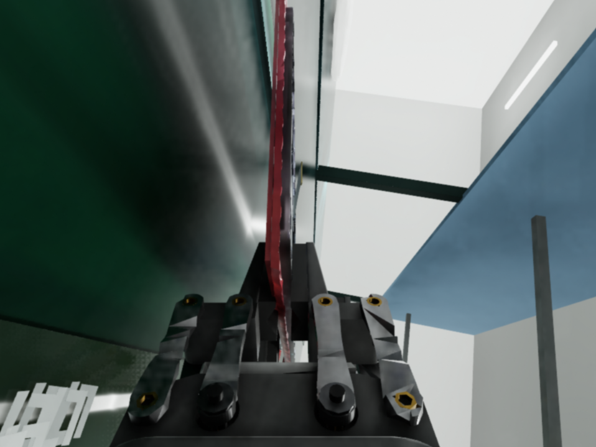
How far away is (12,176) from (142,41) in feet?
0.314

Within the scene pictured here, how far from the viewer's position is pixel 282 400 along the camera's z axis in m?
0.113

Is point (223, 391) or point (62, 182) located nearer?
point (223, 391)

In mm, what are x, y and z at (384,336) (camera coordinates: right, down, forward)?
(32, 41, 136)

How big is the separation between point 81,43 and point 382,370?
16.2 centimetres

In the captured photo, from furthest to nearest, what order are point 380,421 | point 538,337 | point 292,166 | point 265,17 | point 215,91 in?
point 538,337 → point 265,17 → point 292,166 → point 215,91 → point 380,421

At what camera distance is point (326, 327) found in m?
0.136

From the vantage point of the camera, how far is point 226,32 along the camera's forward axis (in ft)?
0.936

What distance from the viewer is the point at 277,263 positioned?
0.121m

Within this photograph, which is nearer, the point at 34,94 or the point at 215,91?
the point at 34,94

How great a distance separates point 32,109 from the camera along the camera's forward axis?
0.126 m

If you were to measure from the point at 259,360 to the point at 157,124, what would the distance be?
175 millimetres

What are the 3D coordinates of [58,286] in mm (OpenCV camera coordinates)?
(-99, 26, 153)

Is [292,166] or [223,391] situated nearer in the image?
[223,391]

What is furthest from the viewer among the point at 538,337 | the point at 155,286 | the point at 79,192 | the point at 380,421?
the point at 538,337

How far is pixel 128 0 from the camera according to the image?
166mm

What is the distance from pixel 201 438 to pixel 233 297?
2.52 inches

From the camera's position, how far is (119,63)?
167mm

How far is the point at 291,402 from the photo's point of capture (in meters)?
0.112

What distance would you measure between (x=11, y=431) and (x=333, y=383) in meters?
0.115

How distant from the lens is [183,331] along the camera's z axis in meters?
0.134

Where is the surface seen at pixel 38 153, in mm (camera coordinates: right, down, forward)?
(-92, -25, 132)

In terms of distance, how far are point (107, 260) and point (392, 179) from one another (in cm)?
116.6
